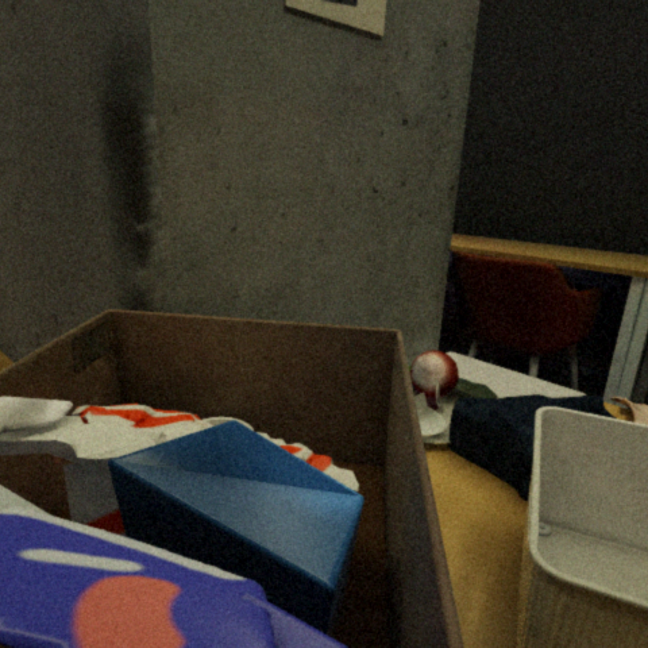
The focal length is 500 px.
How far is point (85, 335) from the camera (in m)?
0.569
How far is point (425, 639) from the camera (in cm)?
24.5
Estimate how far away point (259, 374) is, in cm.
61.6
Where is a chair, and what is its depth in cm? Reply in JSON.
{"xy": [548, 313], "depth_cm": 216.5}
